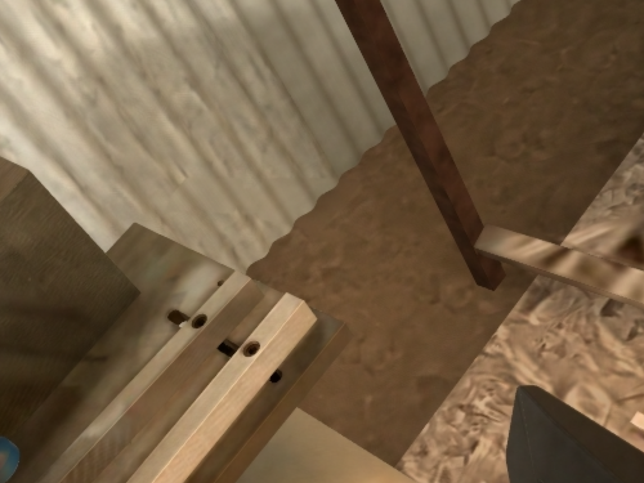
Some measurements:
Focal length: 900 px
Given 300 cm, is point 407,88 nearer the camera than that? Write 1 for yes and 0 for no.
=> 1
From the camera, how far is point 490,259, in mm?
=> The depth is 1756 mm.
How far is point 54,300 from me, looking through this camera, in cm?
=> It's about 58.3 cm away.
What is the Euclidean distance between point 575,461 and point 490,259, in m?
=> Around 1.676 m.
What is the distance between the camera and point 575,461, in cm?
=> About 10.7 cm from the camera.
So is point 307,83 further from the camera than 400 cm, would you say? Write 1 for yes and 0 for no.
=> 0
